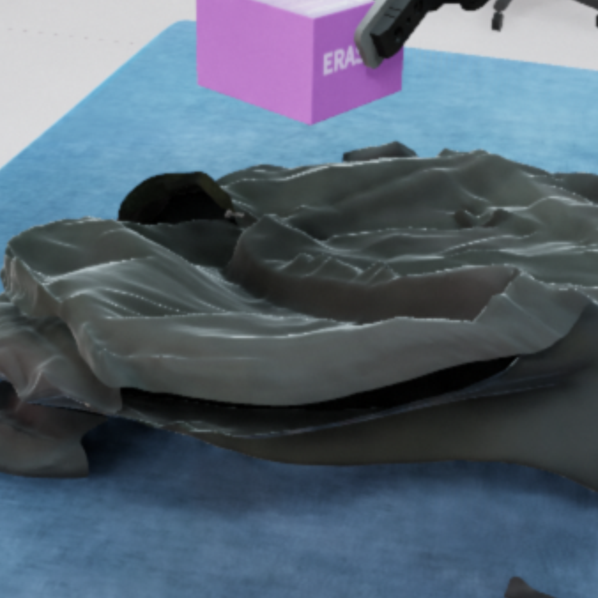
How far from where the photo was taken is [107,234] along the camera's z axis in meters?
0.64

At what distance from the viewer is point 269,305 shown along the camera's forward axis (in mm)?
656

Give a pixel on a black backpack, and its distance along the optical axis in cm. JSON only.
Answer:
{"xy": [584, 322], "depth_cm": 50.8}

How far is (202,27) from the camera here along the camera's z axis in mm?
550

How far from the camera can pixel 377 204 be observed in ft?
2.52

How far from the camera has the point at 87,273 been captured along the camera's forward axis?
571 millimetres

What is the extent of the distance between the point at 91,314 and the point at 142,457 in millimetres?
83

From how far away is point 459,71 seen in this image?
110.5 cm

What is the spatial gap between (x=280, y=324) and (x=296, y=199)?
24.6 cm

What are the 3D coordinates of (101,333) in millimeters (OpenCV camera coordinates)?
(-76, 13, 510)

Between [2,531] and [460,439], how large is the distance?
0.614ft

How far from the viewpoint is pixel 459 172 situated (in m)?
0.80

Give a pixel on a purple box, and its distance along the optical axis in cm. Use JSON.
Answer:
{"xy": [243, 16], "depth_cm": 53.3}

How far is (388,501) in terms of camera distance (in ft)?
1.81

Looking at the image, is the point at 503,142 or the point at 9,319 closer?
the point at 9,319

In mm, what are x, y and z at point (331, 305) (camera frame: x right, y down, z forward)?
(16, 3, 619)

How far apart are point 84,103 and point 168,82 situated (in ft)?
0.27
